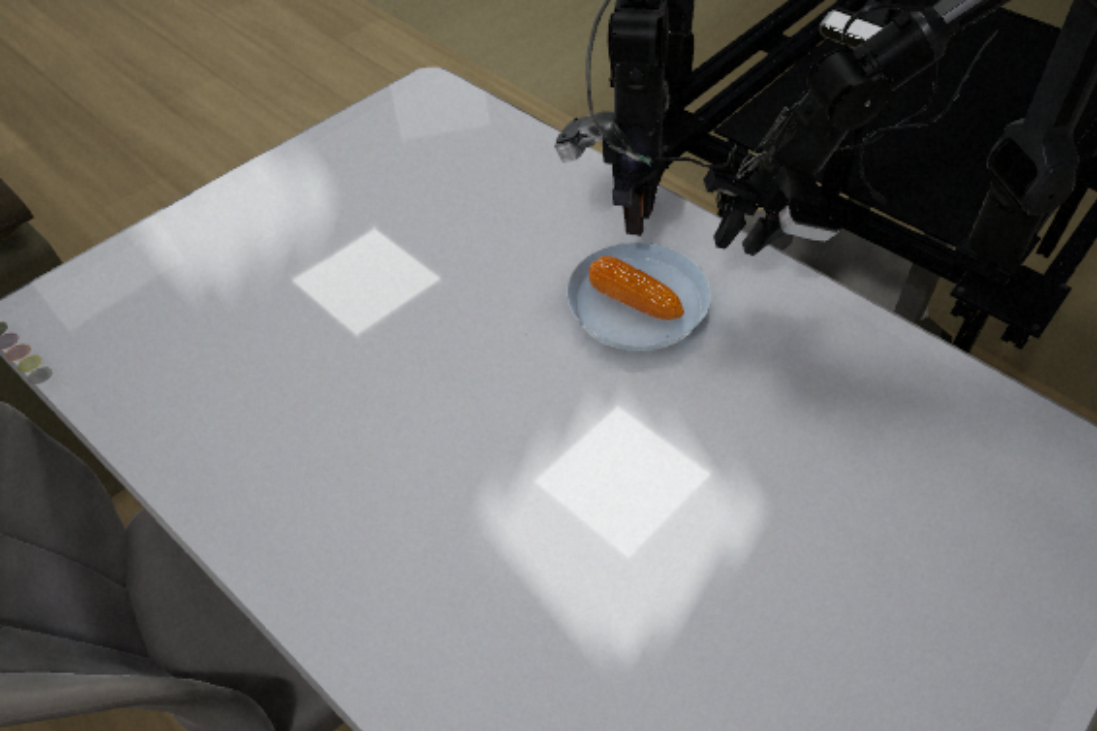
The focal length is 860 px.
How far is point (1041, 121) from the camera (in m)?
0.968
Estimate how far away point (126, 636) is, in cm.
105.8
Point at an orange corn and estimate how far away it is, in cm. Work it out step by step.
Position in the image: (632, 293)
Opposite edges: (589, 266), (683, 313)
Apparent span = √((683 − 589)² + (313 − 266)²) = 105 px
Physical span ≈ 13.3 cm
Distance from the camera = focal length × physical span / apparent span = 860 × 13.3 / 105 = 108.9 cm
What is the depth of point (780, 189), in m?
0.918
